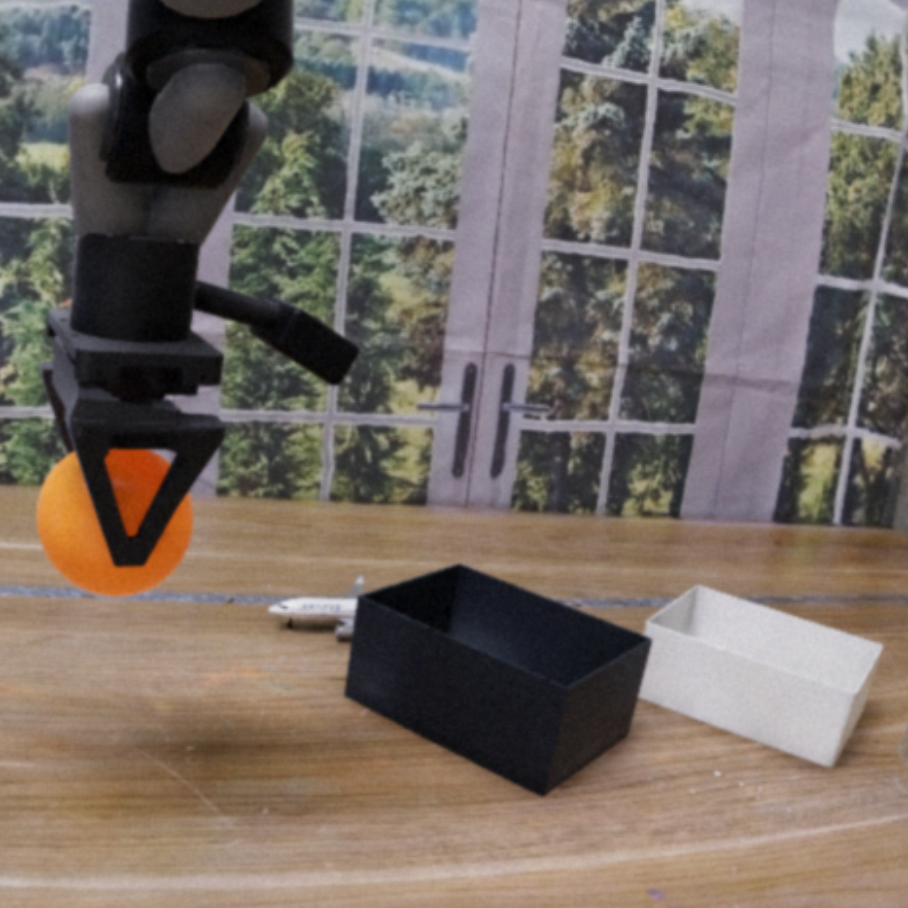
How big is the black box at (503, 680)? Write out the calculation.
Physical size ≈ 19.6 cm
Opposite edges: (354, 622), (629, 730)
Size in pixels = √((629 − 354)² + (730 − 622)²) = 295 px
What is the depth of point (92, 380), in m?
0.407
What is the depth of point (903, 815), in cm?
58.9
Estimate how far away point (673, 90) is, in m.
1.077
